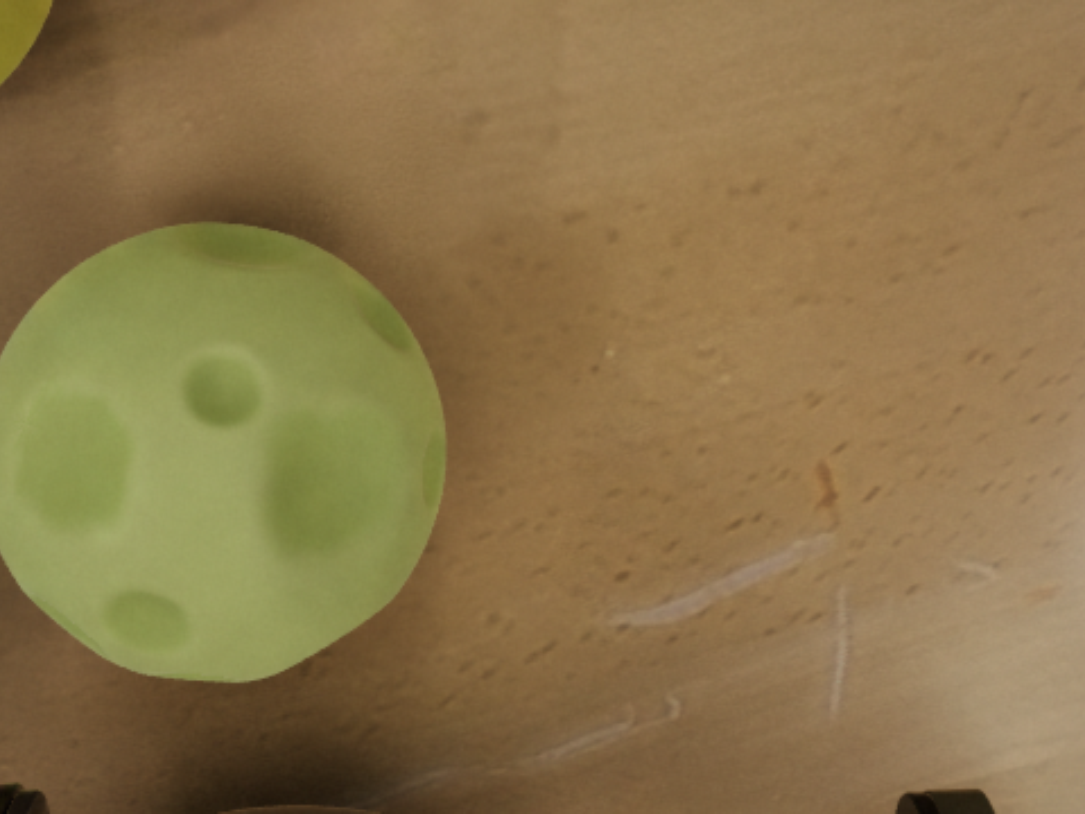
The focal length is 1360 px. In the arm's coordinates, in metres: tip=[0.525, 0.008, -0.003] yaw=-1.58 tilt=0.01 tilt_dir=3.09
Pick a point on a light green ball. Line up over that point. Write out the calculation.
Light green ball: at (290, 455)
Going straight down, the gripper lands at: (474, 453)
Gap right in the image: about -0.023 m
Gap up in the image: about 0.024 m
Image right, in the arm's axes = (cos(yaw), sin(yaw)) = (cos(-1.58), sin(-1.58)) = (-0.009, -1.000)
Image up, in the arm's axes = (-sin(yaw), cos(yaw)) = (1.000, -0.009)
Move = gap right * image right + gap up * image up = -0.023 * (-0.009, -1.000) + 0.024 * (1.000, -0.009) = (0.024, 0.023) m
Goal = tip + move = (0.525, 0.008) + (0.024, 0.023) = (0.549, 0.031) m
Length of the move = sqrt(0.024^2 + 0.023^2) = 0.033 m
Lined up to begin with (within 0.02 m)? 0.033 >= 0.02, so no
